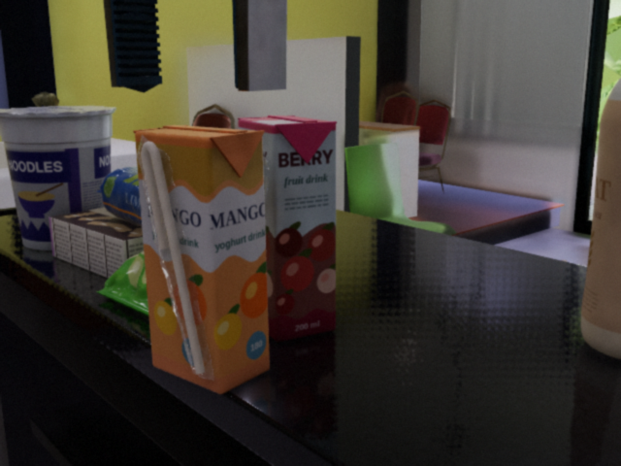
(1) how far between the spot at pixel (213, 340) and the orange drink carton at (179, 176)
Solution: 7.5 centimeters
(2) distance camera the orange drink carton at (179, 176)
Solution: 29.7 centimeters
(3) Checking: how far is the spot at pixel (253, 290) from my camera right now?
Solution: 31.6 centimeters
